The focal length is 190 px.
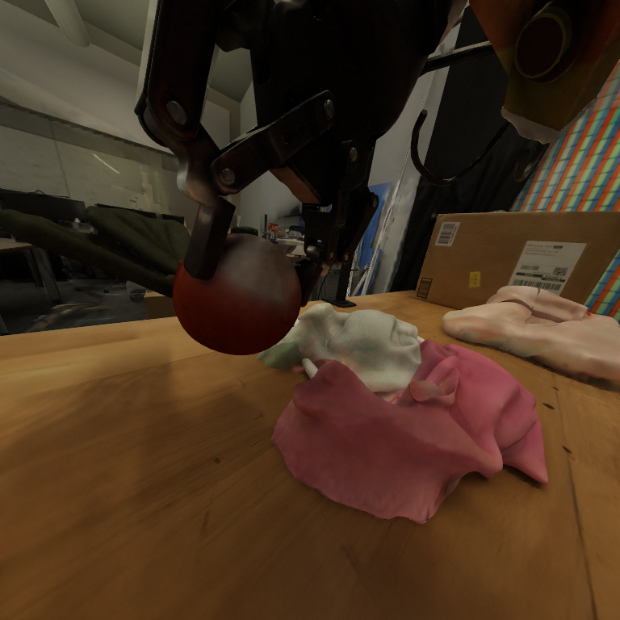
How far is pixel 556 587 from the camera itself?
0.305 ft

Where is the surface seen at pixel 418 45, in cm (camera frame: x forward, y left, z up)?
(8.0, -4.7, 11.4)

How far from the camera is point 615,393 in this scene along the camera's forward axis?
0.269m

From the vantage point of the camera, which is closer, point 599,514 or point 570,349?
point 599,514

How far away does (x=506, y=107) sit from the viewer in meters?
0.112

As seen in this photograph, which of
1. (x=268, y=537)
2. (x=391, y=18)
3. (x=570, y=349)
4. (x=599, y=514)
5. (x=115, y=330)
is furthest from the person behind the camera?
(x=570, y=349)

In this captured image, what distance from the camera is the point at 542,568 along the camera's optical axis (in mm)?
98

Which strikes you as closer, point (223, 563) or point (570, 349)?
point (223, 563)

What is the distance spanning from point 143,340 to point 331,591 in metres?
0.300

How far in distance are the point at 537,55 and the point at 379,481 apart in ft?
0.736

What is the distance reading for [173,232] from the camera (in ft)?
0.537

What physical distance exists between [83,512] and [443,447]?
0.641 feet

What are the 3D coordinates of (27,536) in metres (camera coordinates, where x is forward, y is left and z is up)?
(0.088, 0.134, -0.107)

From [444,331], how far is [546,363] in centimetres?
15.5

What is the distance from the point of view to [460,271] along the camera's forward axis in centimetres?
62.8

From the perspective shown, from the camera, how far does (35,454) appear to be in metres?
0.117

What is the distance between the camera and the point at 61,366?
0.617ft
